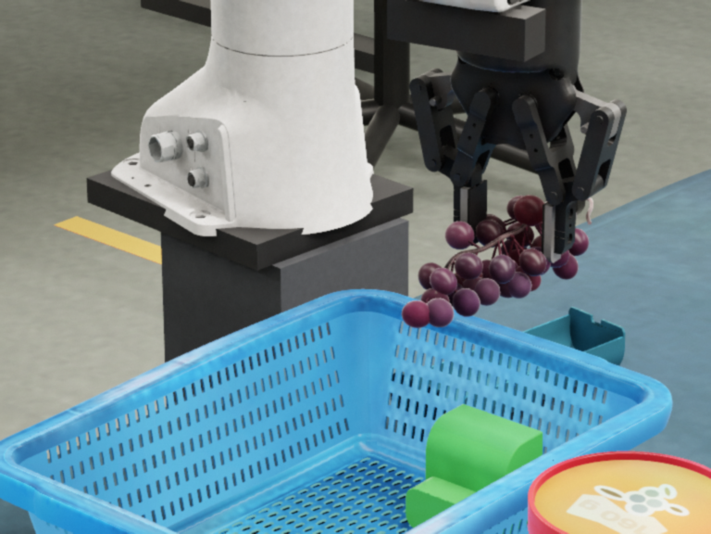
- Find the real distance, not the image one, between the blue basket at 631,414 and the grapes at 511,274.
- 0.11 meters
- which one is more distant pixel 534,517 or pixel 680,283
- pixel 680,283
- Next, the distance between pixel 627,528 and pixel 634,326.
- 0.55 meters
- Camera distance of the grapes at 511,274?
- 1.64 meters
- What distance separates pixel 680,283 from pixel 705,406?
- 0.21 meters
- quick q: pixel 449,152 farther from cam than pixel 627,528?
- yes
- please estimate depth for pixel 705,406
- 1.87 meters
